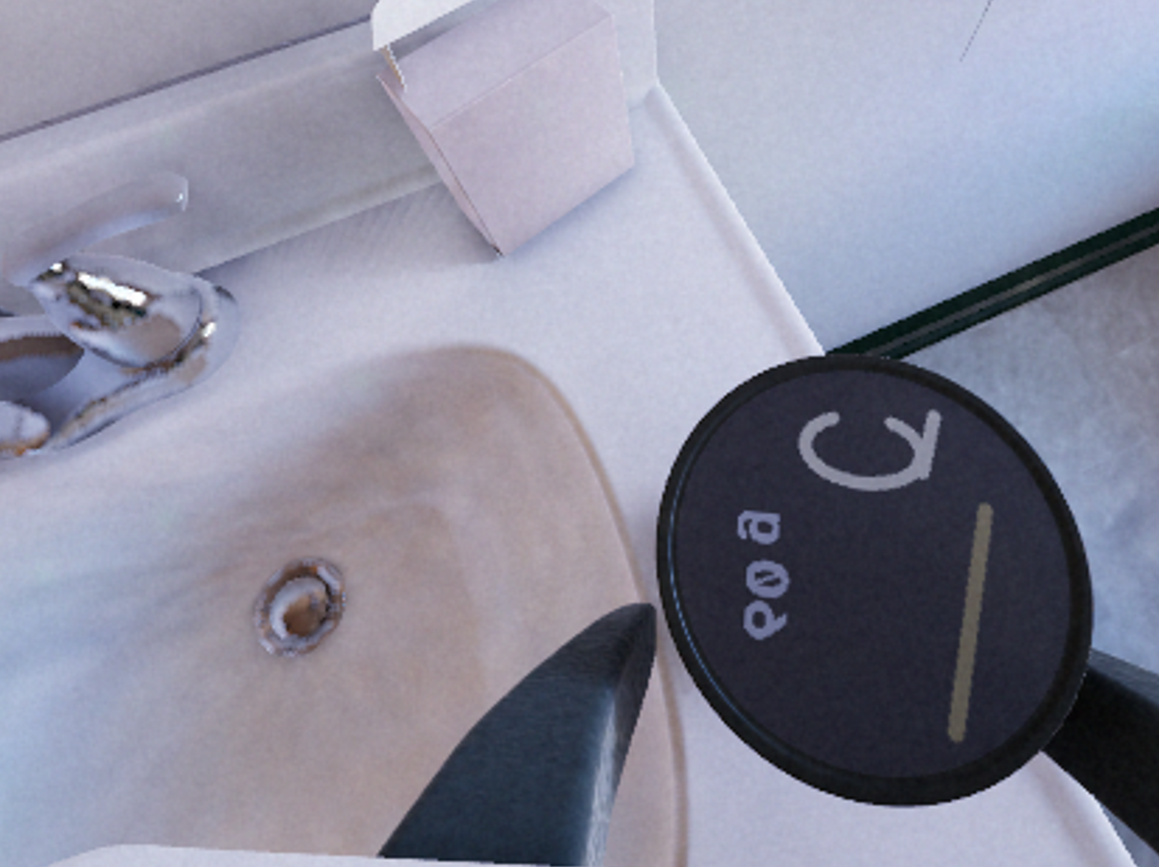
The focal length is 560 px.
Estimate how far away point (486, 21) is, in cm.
21.3
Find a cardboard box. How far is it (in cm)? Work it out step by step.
Pixel: (503, 93)
Edge pixels: (412, 129), (603, 7)
Span in pixels = √((603 - 412)² + (129 - 7)²) = 227 px
Real span ≈ 8.5 cm
Depth = focal length · real span / span in pixels = 560 · 8.5 / 227 = 21.0 cm
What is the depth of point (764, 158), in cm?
44.0
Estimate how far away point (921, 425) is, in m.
0.108
